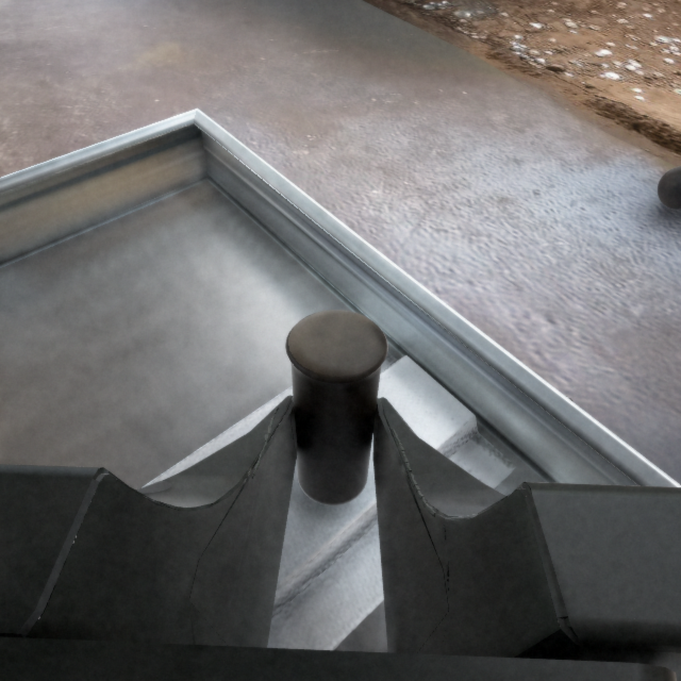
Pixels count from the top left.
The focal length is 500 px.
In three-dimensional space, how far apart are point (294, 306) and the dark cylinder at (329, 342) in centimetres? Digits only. 11.8
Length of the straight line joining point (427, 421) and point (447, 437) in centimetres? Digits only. 1.0
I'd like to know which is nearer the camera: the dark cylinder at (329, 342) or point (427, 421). dark cylinder at (329, 342)
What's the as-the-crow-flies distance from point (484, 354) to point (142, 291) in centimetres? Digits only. 16.4
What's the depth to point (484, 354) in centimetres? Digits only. 17.8
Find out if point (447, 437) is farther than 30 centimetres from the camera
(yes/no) no
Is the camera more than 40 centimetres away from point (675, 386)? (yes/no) no
